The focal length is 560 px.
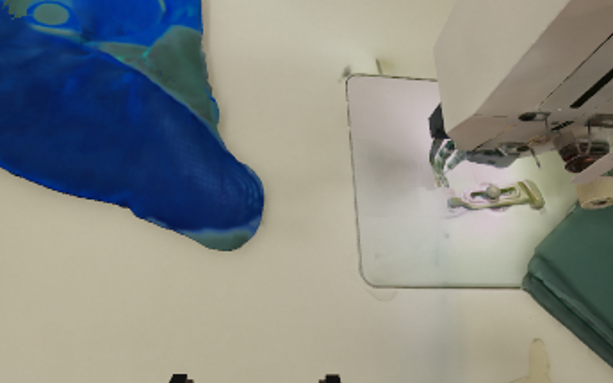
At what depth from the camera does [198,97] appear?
1.351ft

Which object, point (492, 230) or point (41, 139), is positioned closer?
point (41, 139)

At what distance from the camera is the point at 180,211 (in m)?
0.375

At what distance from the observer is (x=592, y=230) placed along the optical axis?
16.81 inches

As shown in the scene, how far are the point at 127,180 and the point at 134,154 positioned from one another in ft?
0.063

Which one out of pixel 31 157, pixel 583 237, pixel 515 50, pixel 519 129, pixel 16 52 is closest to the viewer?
pixel 515 50

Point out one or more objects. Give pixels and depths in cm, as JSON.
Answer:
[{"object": "small beige cylinder", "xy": [606, 189], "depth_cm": 29.8}]

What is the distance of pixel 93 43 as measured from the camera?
16.17 inches

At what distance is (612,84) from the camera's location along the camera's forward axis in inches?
10.67

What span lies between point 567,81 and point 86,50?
1.051ft

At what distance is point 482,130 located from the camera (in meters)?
0.318

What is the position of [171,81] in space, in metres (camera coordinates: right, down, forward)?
(-0.099, -0.081, 0.410)

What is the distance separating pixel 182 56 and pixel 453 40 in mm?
204

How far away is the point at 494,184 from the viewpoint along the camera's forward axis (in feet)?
1.451

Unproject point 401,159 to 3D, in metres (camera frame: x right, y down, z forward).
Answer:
(0.074, -0.025, 0.436)

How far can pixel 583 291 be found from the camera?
1.329 ft

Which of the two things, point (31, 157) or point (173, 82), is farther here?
point (173, 82)

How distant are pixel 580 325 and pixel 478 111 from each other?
0.683ft
